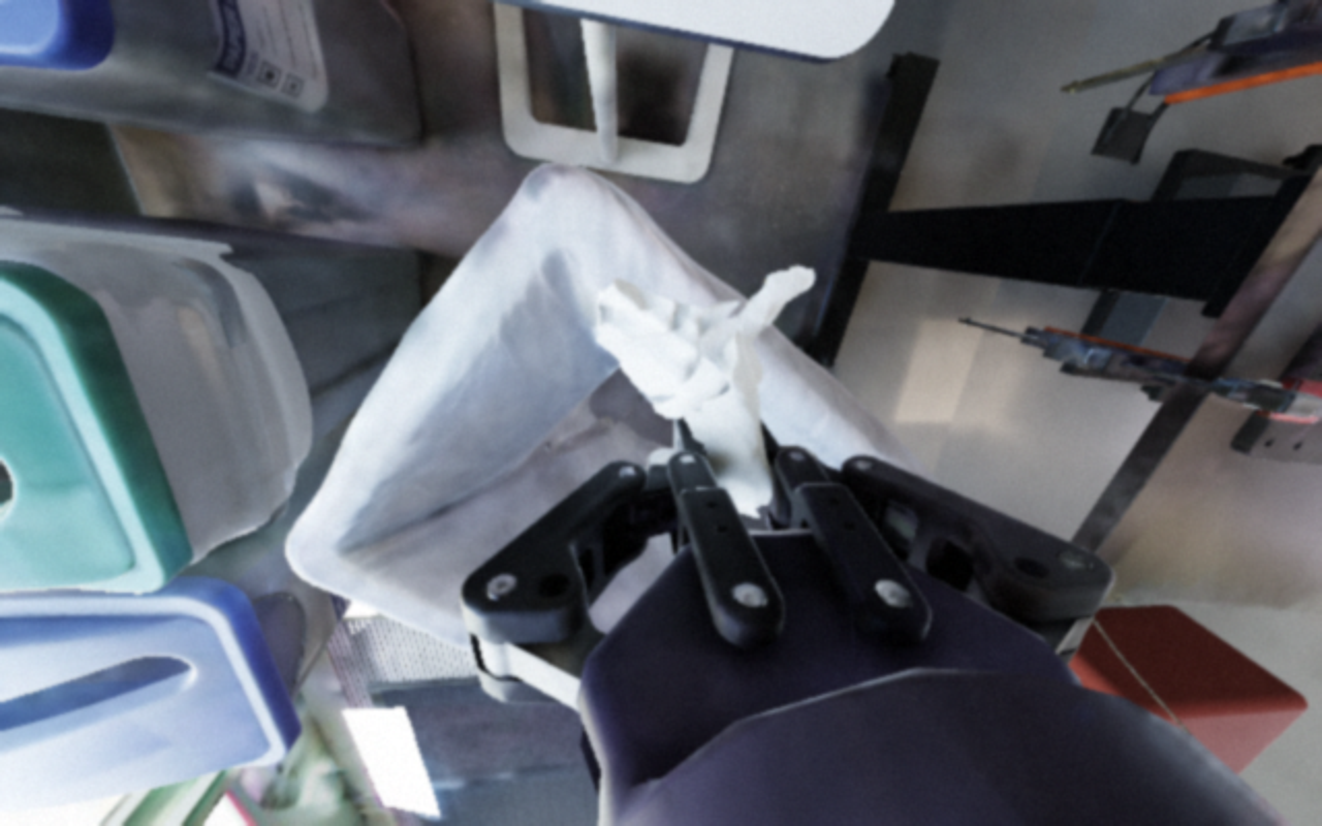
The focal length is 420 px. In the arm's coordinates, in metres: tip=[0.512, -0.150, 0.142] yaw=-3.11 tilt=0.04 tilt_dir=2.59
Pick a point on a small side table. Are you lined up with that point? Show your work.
Small side table: pixel (717, 19)
Where the gripper would land: (691, 379)
Offset right in the picture ≈ 0.029 m
Offset up in the picture ≈ 0.200 m
Picture right, in the arm's axes = (cos(yaw), sin(yaw)) = (cos(-3.11), sin(-3.11)) = (-1.000, -0.032)
Picture up, in the arm's axes = (-sin(yaw), cos(yaw)) = (0.032, -1.000)
Move = offset right · picture right + offset up · picture up = 0.029 · (-1.000, -0.032) + 0.200 · (0.032, -1.000) = (-0.023, -0.201) m
New position = tip + move = (0.512, -0.150) + (-0.023, -0.201) = (0.489, -0.351) m
Length of the move = √((-0.023)² + (-0.201)²) = 0.202 m
Lined up (within 0.02 m)? 0.202 ≥ 0.02, so no
